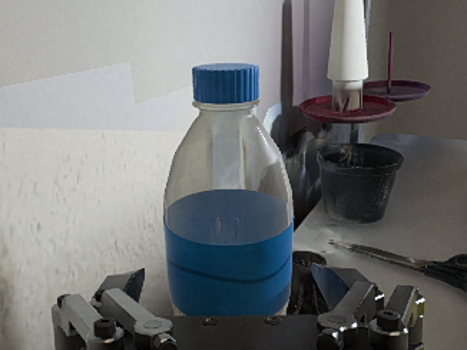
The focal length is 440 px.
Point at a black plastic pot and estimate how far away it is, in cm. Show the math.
Location: (354, 198)
Opposite edges: (321, 183), (393, 183)
Apparent span = 393 - 321 = 72 px
Actual span ≈ 8.4 cm
Distance = focal length * actual span / apparent span = 440 * 8.4 / 72 = 51.3 cm
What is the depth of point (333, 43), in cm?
55.5
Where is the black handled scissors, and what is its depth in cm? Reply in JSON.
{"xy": [463, 281], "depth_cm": 40.0}
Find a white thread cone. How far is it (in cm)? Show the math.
Location: (350, 12)
Opposite edges: (330, 47), (364, 47)
Apparent span = 364 - 330 = 34 px
Actual span ≈ 4.2 cm
Distance = focal length * actual span / apparent span = 440 * 4.2 / 34 = 54.4 cm
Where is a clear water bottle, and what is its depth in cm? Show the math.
Location: (222, 148)
Opposite edges: (163, 207), (292, 207)
Apparent span = 292 - 163 = 129 px
Actual span ≈ 6.0 cm
Distance = focal length * actual span / apparent span = 440 * 6.0 / 129 = 20.5 cm
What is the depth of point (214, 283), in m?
0.197
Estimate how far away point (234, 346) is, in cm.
12.2
